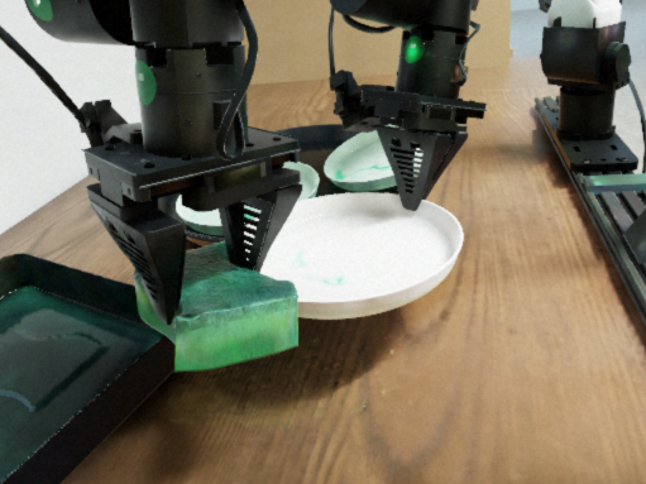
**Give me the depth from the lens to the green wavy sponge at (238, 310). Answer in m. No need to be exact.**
0.26 m

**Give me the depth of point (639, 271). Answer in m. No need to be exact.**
0.41 m

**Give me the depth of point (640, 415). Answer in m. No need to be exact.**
0.32 m

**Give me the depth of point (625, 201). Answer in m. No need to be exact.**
0.50 m

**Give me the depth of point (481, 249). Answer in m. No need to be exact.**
0.49 m

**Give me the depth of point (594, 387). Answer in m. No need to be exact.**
0.35 m

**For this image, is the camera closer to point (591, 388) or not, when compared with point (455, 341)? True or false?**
true

